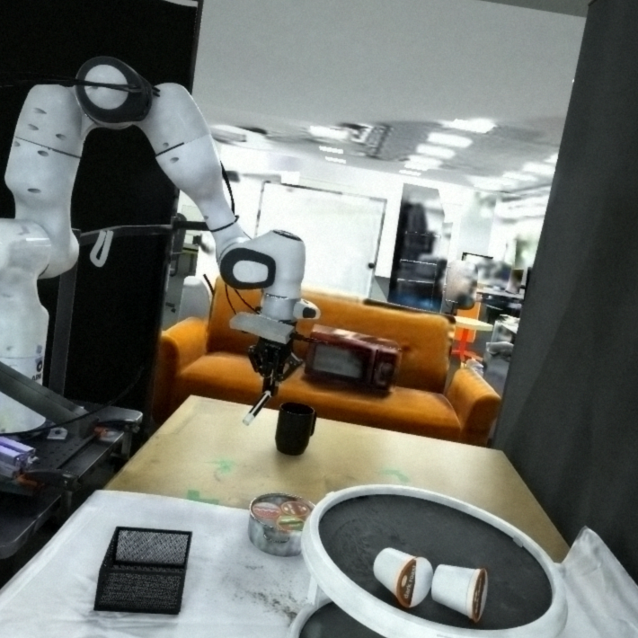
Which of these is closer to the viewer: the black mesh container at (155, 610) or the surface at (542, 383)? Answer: the black mesh container at (155, 610)
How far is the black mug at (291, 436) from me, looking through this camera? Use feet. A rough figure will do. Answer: 4 ft
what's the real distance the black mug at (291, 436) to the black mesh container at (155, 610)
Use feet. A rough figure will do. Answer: 2 ft
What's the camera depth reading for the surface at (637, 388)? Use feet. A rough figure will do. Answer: 3 ft
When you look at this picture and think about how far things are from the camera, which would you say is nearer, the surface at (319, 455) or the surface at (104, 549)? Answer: the surface at (104, 549)
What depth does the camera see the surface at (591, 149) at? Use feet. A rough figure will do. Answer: 4 ft
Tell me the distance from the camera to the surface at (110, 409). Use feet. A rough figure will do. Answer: 4 ft
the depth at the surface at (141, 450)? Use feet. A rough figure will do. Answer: 4 ft
